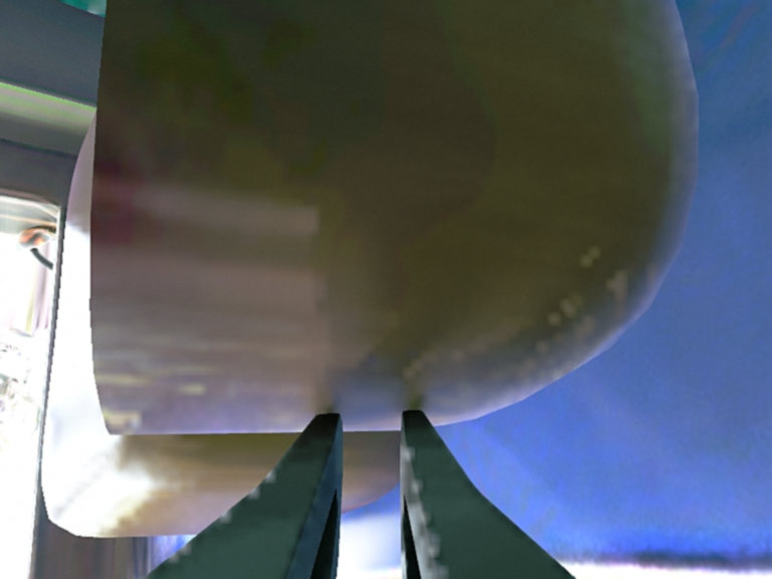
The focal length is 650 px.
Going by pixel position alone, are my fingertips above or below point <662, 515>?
In the picture, the fingertips are above point <662, 515>.
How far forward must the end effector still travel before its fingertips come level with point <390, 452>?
Point <390, 452>: 0.072 meters.
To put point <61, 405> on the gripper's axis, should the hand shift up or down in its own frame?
Move the gripper down.
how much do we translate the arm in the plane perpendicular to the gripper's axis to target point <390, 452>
0.004 meters right and 0.074 meters down.
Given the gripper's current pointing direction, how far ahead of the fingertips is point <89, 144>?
It's 0.187 meters.
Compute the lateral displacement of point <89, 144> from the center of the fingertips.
0.126 meters left, roughly.
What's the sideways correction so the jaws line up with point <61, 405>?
Looks like 0.121 meters left.
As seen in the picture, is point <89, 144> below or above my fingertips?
In the picture, point <89, 144> is above the fingertips.
